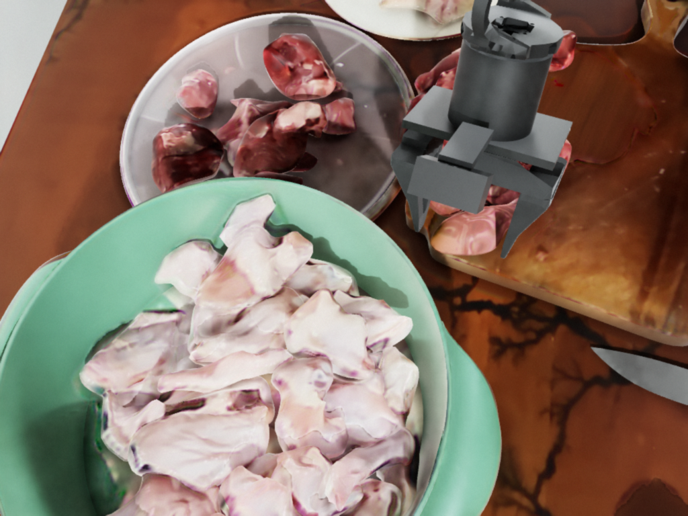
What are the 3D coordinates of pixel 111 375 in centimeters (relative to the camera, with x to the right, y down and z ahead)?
(-16.4, 8.3, 48.1)

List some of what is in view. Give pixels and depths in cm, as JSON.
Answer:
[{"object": "knife", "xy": [641, 372], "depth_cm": 49.6}, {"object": "raw chicken", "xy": [246, 273], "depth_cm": 46.7}]

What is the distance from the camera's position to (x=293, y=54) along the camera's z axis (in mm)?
589

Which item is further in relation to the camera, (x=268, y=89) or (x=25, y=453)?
(x=268, y=89)

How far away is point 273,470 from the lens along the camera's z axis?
41.8 cm

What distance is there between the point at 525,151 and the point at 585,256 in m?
0.13

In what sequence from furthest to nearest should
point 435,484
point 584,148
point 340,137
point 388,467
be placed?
1. point 340,137
2. point 584,148
3. point 388,467
4. point 435,484

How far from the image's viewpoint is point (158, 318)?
0.52 meters

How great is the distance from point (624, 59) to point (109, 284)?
47.1 cm

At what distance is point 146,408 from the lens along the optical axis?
1.470 ft

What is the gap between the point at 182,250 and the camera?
1.638 feet

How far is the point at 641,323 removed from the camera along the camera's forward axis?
49.5cm

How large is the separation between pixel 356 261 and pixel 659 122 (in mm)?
289

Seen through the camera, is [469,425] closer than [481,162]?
Yes

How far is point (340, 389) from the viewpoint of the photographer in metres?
0.42

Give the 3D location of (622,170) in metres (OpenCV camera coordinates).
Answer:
(0.225, -0.070, 0.550)

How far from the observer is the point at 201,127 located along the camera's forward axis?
0.59 meters

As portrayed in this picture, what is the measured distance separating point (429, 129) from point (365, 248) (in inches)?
3.57
